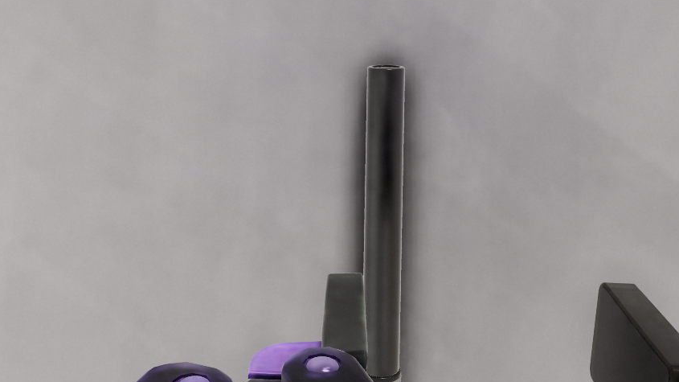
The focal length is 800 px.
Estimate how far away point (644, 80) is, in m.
0.21
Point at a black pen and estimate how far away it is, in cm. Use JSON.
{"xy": [378, 312], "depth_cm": 21.1}
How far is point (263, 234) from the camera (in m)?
0.22
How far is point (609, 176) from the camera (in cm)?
21.5
